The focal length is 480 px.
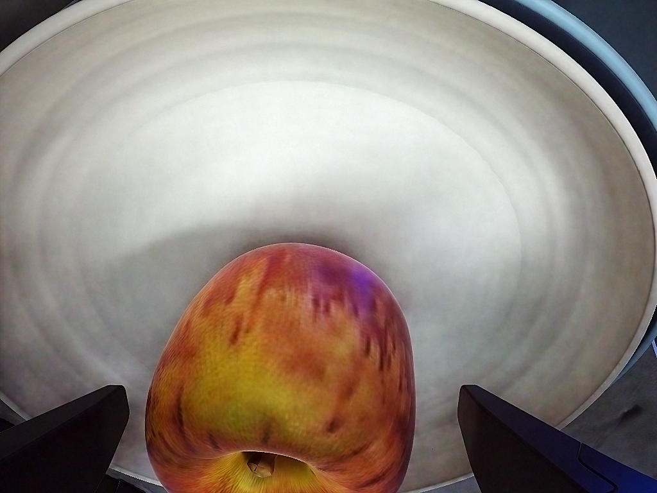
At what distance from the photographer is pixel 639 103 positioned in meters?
0.097

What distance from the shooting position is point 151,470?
0.189m

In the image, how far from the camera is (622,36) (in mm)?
847

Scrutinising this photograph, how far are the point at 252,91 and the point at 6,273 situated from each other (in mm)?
93

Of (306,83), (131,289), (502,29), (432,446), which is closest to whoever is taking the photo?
(502,29)

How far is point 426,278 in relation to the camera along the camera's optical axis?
0.510 feet

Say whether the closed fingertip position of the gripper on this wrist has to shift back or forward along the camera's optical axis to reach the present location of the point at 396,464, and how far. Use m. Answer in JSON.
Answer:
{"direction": "back", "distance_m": 0.019}

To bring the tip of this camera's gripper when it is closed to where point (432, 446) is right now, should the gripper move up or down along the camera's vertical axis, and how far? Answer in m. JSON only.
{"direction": "down", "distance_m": 0.043}

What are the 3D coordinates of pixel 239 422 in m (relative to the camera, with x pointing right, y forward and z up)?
(-0.018, 0.095, -0.035)

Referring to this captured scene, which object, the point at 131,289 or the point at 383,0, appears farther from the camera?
the point at 131,289

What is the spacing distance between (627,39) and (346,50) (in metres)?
0.961

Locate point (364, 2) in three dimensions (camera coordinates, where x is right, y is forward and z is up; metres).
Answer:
(0.007, 0.095, 0.048)

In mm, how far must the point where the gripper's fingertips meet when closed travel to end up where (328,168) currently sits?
61

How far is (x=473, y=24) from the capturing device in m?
0.092

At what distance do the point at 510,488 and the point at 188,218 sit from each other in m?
0.105

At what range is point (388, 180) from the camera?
133mm

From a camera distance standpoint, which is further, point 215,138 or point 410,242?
point 410,242

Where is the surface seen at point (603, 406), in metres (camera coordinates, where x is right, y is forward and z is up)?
(0.139, 0.245, -0.081)

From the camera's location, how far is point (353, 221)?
141 mm

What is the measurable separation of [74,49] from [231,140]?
0.040 metres

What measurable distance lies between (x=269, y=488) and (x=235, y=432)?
31 mm

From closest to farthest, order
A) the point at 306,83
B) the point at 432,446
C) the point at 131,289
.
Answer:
the point at 306,83 → the point at 131,289 → the point at 432,446

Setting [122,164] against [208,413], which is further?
[122,164]

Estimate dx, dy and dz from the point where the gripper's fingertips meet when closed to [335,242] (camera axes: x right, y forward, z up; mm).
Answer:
(11, 21, 40)

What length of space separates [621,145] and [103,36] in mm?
110

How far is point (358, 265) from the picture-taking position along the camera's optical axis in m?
0.132

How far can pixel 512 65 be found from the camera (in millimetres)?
103
